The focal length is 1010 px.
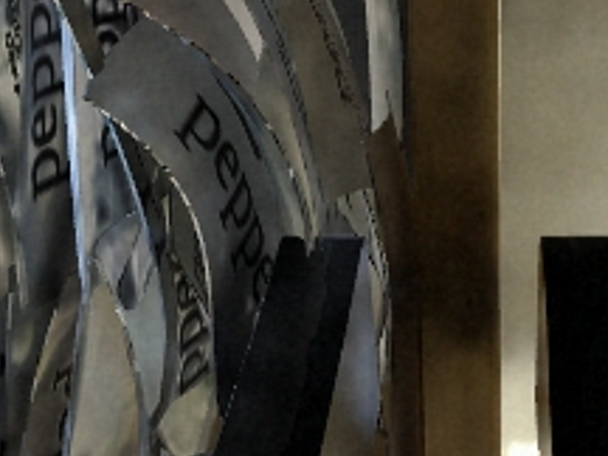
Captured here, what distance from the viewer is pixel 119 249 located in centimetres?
9.8

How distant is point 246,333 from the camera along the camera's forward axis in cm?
9.6

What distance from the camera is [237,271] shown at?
9.3cm

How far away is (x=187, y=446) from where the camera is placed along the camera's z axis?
111 mm

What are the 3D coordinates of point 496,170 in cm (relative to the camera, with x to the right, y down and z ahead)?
(1.8, -0.6, 9.5)

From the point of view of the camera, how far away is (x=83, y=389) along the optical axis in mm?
98

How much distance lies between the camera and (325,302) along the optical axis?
84 mm

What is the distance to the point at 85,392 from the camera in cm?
9.9

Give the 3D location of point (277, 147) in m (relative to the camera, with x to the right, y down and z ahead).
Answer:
(-0.002, -0.007, 0.086)

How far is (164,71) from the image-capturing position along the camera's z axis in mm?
89

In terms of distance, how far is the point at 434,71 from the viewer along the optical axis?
0.093 meters
